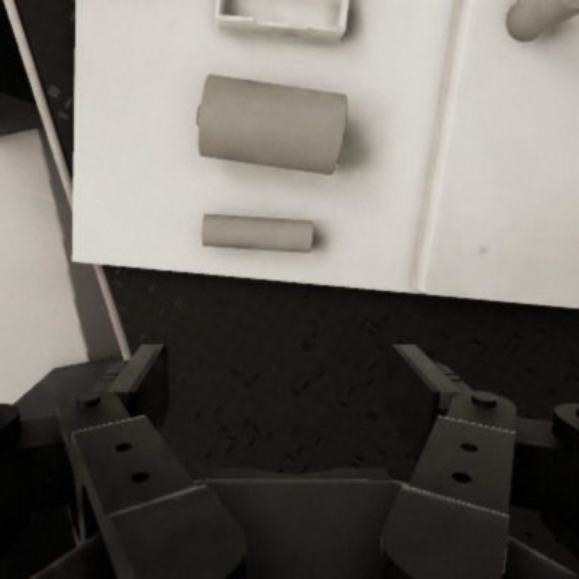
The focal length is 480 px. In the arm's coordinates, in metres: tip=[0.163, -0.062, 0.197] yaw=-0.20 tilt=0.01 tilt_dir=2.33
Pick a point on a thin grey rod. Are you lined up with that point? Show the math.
Thin grey rod: at (277, 229)
Going straight down, the gripper lands at: (270, 299)
Gap right in the image ≈ 0.003 m
Gap up in the image ≈ 0.037 m
Image right, in the arm's axes = (cos(yaw), sin(yaw)) = (cos(-0.20), sin(-0.20)) = (0.980, -0.199)
Image up, in the arm's axes = (-sin(yaw), cos(yaw)) = (0.199, 0.980)
Move = gap right · image right + gap up · image up = 0.003 · (0.980, -0.199) + 0.037 · (0.199, 0.980) = (0.010, 0.036) m
New position = tip + move = (0.163, -0.062) + (0.010, 0.036) = (0.173, -0.026) m
Length of the move = √(0.010² + 0.036²) = 0.037 m
Lined up (within 0.02 m)? 0.037 ≥ 0.02, so no
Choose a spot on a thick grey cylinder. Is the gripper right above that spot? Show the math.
Thick grey cylinder: at (268, 110)
Going straight down, the gripper lands at: (270, 299)
Gap right in the image ≈ -0.002 m
Gap up in the image ≈ 0.085 m
Image right, in the arm's axes = (cos(yaw), sin(yaw)) = (cos(-0.20), sin(-0.20)) = (0.980, -0.199)
Image up, in the arm's axes = (-sin(yaw), cos(yaw)) = (0.199, 0.980)
Move = gap right · image right + gap up · image up = -0.002 · (0.980, -0.199) + 0.085 · (0.199, 0.980) = (0.015, 0.084) m
New position = tip + move = (0.163, -0.062) + (0.015, 0.084) = (0.178, 0.022) m
Length of the move = √(0.015² + 0.084²) = 0.085 m
Lined up (within 0.02 m)? 0.085 ≥ 0.02, so no
